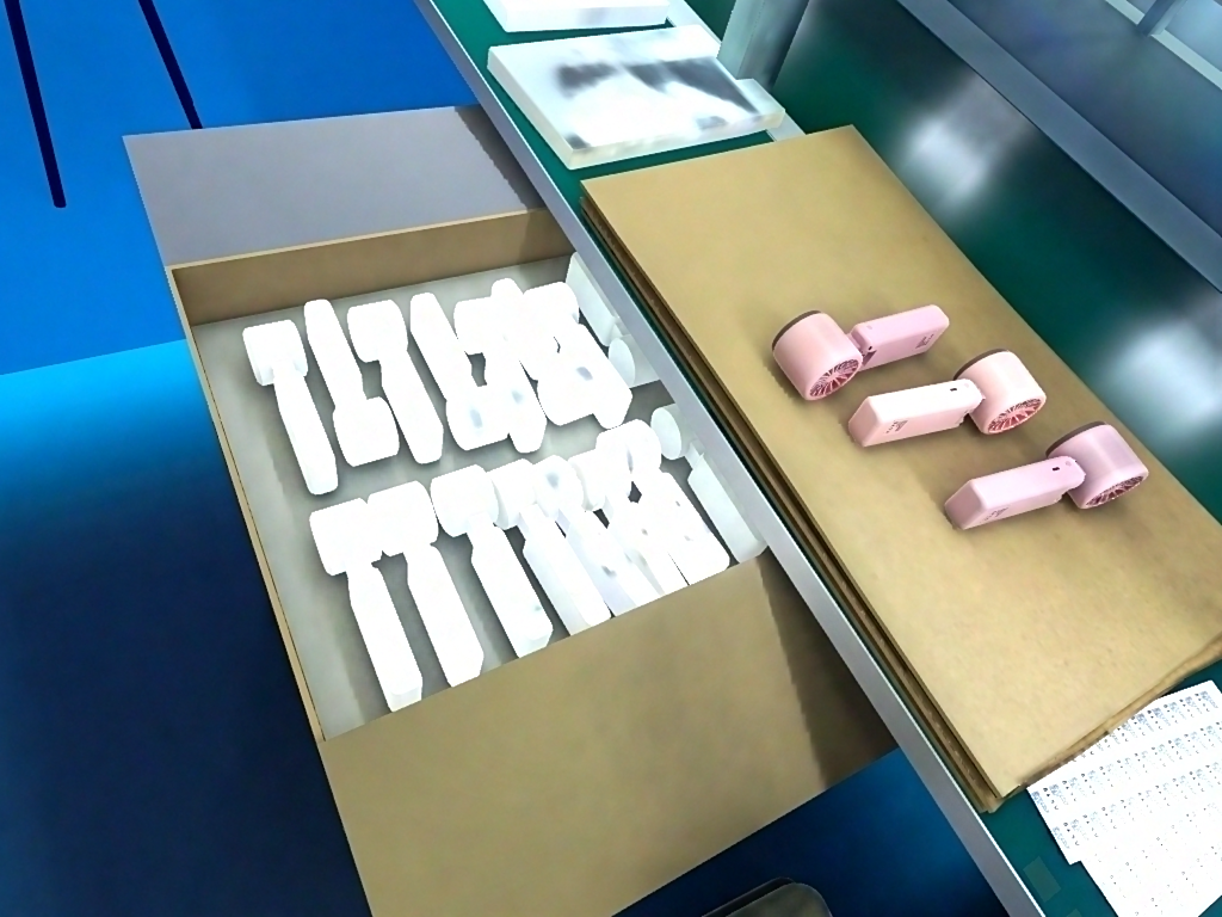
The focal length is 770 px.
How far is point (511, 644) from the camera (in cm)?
66.9
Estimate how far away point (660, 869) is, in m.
0.60
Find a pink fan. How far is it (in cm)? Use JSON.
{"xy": [997, 405], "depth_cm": 67.1}
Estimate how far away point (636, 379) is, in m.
0.82
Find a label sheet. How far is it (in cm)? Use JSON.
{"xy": [1143, 786], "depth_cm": 57.3}
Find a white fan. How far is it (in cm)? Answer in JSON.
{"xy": [281, 350], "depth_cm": 72.2}
